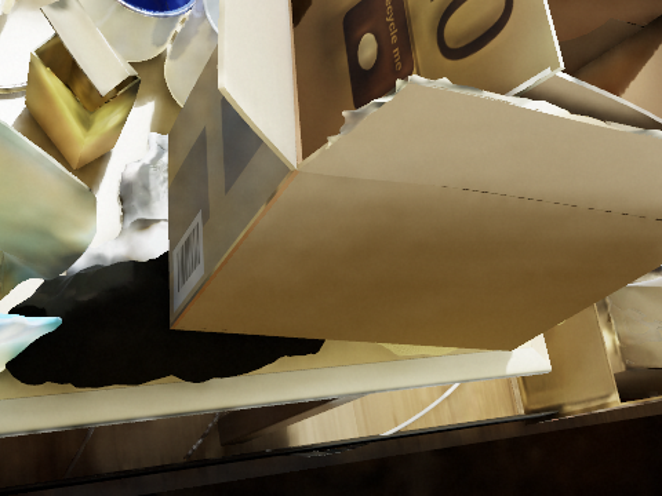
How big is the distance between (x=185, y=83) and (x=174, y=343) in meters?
0.255

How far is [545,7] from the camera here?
392 millimetres

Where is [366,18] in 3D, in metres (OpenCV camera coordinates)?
(0.019, -0.126, 0.485)

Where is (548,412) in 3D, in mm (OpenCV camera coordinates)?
(426, 323, 1743)

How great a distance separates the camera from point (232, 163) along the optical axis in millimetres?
521

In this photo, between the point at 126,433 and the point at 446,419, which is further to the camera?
the point at 446,419

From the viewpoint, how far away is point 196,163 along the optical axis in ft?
1.943

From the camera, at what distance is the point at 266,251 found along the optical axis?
1.678 feet

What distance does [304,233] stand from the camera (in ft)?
1.624

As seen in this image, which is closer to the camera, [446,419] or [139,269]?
[139,269]

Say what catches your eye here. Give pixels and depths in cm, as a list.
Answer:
- small cardboard box (91, 75): 61.6 cm

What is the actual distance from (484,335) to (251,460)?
933 millimetres

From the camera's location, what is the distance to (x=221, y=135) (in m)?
0.548

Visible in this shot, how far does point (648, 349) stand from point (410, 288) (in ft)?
3.857

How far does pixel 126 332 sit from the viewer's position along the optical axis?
598 millimetres

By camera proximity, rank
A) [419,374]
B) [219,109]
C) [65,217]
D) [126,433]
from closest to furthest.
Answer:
[65,217] → [219,109] → [419,374] → [126,433]

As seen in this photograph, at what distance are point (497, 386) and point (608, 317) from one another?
27.6 centimetres

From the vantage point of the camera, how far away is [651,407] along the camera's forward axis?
201.5cm
